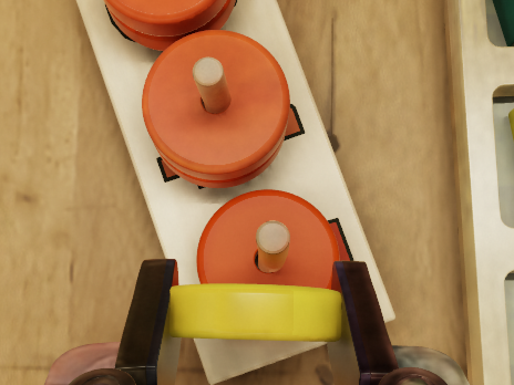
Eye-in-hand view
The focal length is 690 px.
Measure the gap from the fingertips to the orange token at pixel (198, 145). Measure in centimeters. About 4.2 centimeters straight-line.
